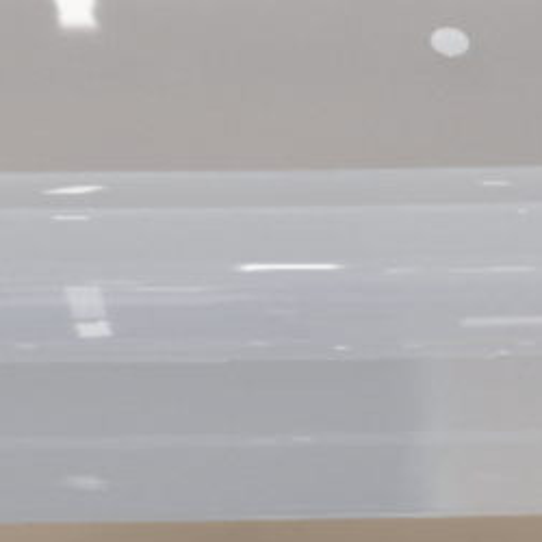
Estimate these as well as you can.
- Depth estimate for pixel <413, 538>, please.
Options: 0.145 metres | 0.080 metres
- 0.145 metres
- Estimate how far pixel <345, 538> lies from pixel <413, 538> in the physical scene. [m]
- 0.009 metres
- how far away is pixel <259, 534> from pixel <295, 530>
[m]
- 0.005 metres
